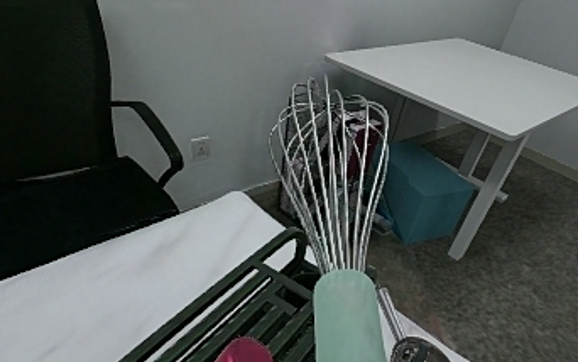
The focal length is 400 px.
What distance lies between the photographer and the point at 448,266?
1884 mm

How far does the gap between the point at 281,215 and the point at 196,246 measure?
132.6cm

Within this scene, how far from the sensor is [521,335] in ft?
5.096

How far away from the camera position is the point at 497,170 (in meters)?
1.699

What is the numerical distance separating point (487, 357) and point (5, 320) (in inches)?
61.22

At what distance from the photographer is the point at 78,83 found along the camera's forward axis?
121.7 centimetres

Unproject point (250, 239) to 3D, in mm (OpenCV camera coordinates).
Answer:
(-75, 131, 790)

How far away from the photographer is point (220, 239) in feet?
2.553

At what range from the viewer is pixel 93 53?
1.226 m

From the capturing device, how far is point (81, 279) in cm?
64.5

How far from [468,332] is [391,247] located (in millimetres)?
550

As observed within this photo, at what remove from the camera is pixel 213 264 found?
0.714 metres

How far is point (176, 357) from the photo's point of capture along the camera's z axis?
265 mm

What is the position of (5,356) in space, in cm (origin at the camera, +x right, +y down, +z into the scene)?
(-38.5, 24.5, 51.2)

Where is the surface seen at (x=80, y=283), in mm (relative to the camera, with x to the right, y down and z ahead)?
(-342, 179, 639)
